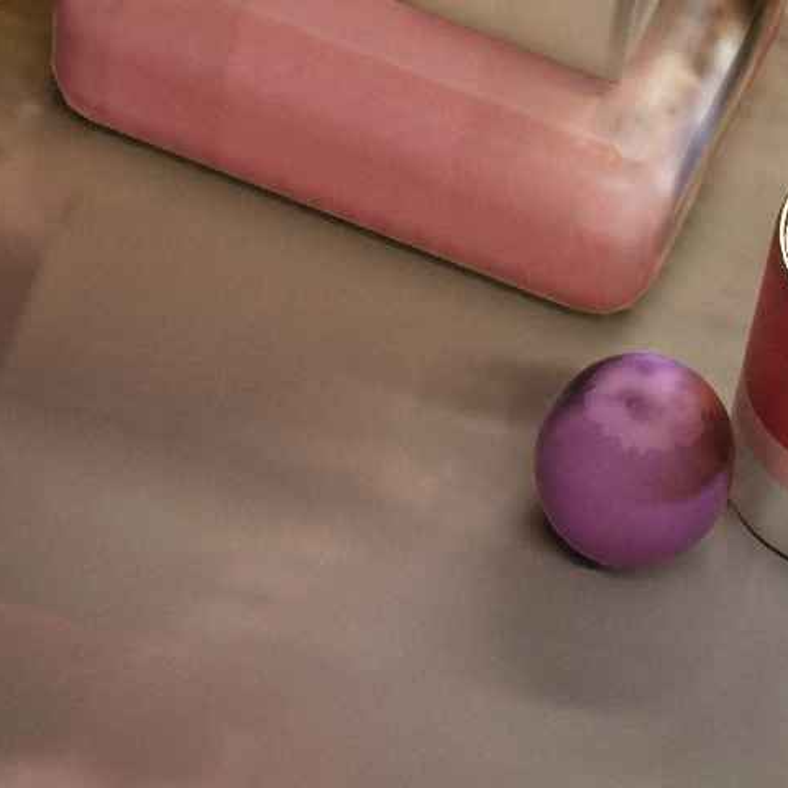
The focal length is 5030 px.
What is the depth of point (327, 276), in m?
1.360
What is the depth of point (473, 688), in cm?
128.9
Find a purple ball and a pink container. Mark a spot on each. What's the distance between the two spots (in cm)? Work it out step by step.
Purple ball: pixel (662, 486), depth ≈ 127.0 cm
Pink container: pixel (452, 173), depth ≈ 132.4 cm
Gap across the image ≈ 9.8 cm
Depth gap = 132.4 - 127.0 = 5.4 cm
Total distance = sqrt(gap across the image^2 + depth gap^2) = sqrt(9.8^2 + 5.4^2) = 11.2 cm
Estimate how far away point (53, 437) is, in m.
1.320
